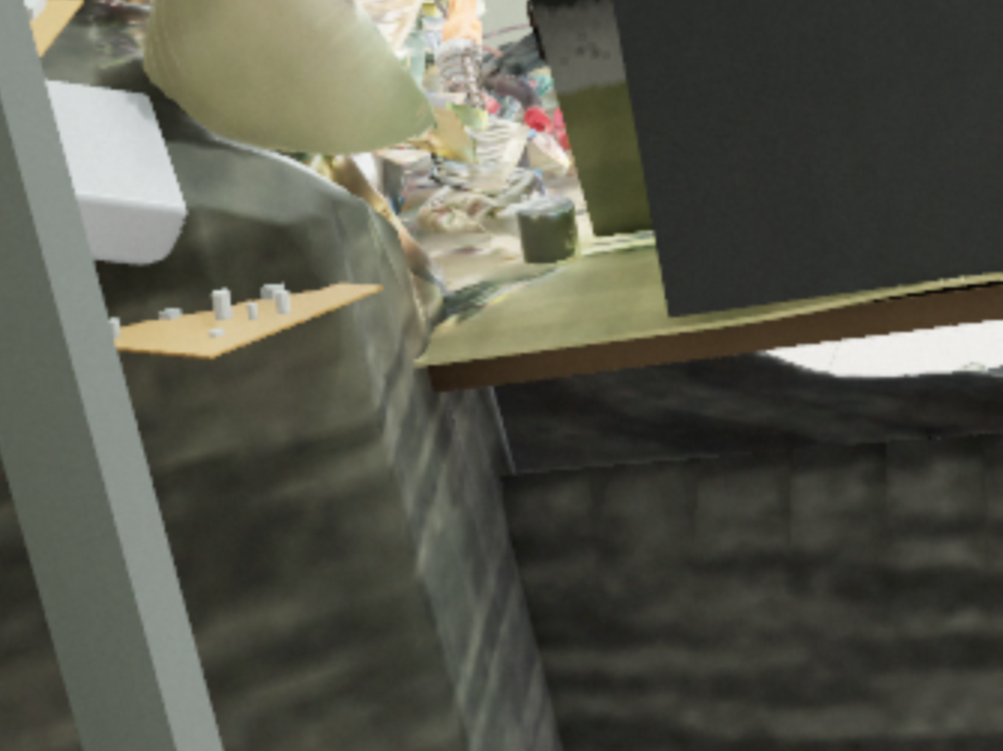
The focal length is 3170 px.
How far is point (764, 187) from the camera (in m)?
2.086
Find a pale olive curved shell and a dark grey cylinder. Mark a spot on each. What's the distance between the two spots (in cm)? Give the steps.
Pale olive curved shell: pixel (267, 64), depth ≈ 211.2 cm
Dark grey cylinder: pixel (558, 237), depth ≈ 230.6 cm
Gap in the image plane ≈ 24.4 cm
Depth gap = 230.6 - 211.2 = 19.4 cm
Straight-line distance = √(gap in the image plane² + depth gap²) = √(24.4² + 19.4²) = 31.2 cm
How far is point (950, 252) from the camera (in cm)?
206.7
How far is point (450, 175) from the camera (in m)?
2.261
